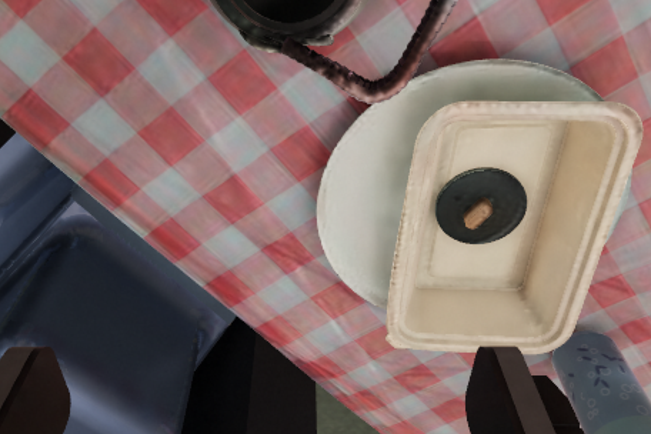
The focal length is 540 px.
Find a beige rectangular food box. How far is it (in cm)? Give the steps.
Position in the image: (536, 139)
Endpoints: (402, 206), (605, 243)
Size in pixels = √((605 - 402)² + (243 - 206)²) = 206 px
Real size ≈ 12.4 cm
Distance = focal length × real size / size in pixels = 540 × 12.4 / 206 = 32.5 cm
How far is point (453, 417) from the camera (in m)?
0.529
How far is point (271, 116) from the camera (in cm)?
34.9
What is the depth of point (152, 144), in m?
0.361
